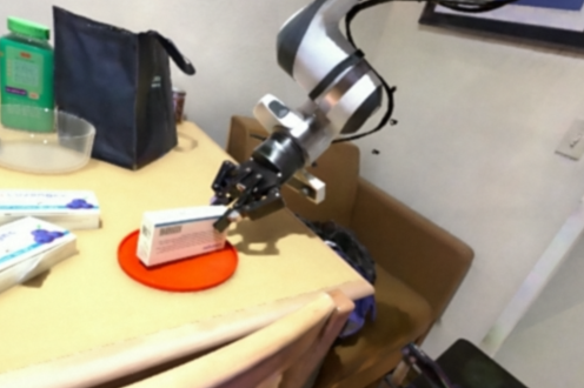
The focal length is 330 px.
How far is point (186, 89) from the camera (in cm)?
108.2
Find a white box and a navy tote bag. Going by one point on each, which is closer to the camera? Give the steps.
White box: at (184, 226), depth ≈ 43.6 cm
Navy tote bag: at (92, 64), depth ≈ 60.1 cm
Depths: 43.6 < 60.1
Answer: white box
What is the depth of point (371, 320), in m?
1.012
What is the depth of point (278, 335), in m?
0.270
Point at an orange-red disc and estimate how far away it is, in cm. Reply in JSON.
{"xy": [204, 265], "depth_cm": 47.6}
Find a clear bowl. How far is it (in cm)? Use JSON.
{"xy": [15, 141], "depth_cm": 49.5}
